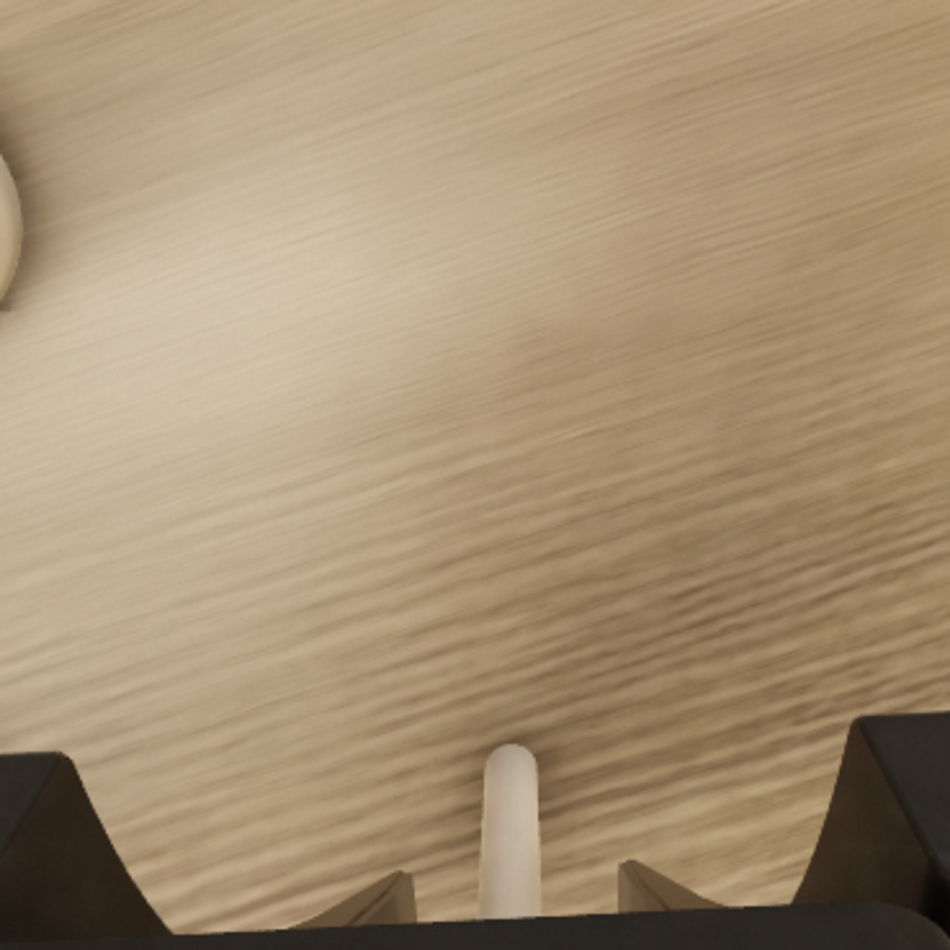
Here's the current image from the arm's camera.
Q: tool tip to the point at (897, 552), in tool frame
A: right by 2.6 inches / up by 1.2 inches / forward by 1.5 inches
Q: How much should the hand move up or down, in its own frame, to line up with the point at (709, 32)?
A: up by 4.5 inches
Q: Which way, and how far, should the hand shift sideways to be centered on the point at (709, 32)?
A: right by 1.3 inches
Q: how far do the fingers have to go forward to get to the point at (709, 32)
A: roughly 2.3 inches
